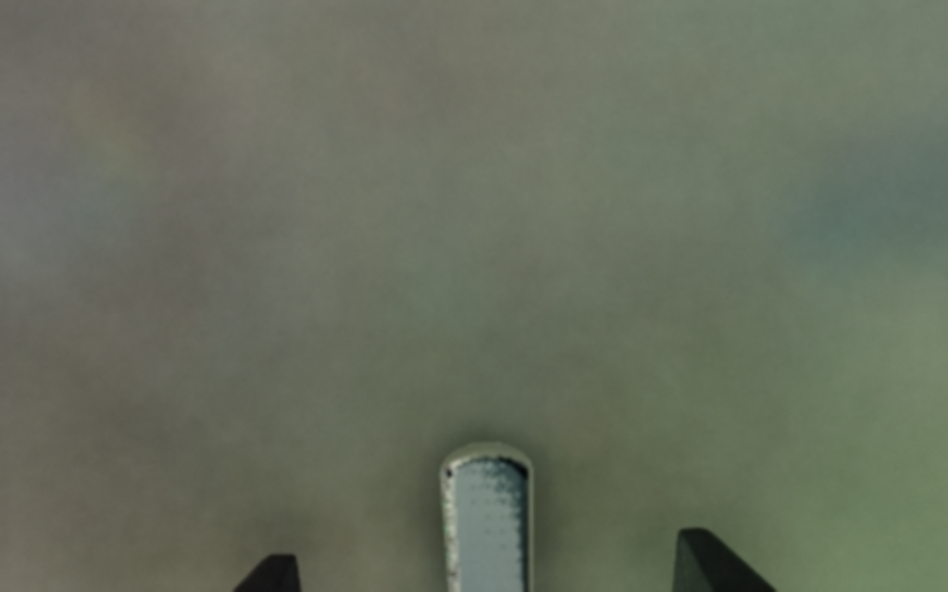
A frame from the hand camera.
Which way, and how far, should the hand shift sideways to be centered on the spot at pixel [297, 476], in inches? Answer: left by 0.8 in
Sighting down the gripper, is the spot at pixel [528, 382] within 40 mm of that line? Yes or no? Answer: yes
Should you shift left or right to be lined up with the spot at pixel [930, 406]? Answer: right
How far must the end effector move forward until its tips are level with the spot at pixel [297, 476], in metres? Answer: approximately 0.008 m
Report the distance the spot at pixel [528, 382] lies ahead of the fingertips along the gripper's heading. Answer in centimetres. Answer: approximately 0.6 cm
